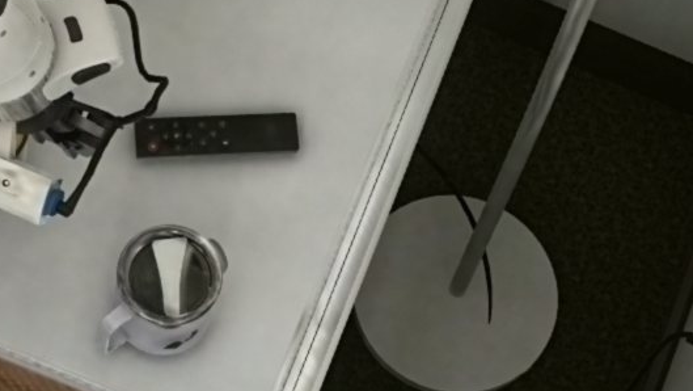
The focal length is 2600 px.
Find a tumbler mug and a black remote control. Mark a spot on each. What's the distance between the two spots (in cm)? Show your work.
Tumbler mug: at (185, 336), depth ≈ 230.3 cm
Black remote control: at (250, 135), depth ≈ 242.1 cm
Offset in the image plane ≈ 18.8 cm
Depth offset = 242.1 - 230.3 = 11.8 cm
Distance = √(offset in the image plane² + depth offset²) = √(18.8² + 11.8²) = 22.2 cm
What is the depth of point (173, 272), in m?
2.273
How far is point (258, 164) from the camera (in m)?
2.428
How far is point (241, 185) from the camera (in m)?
2.418
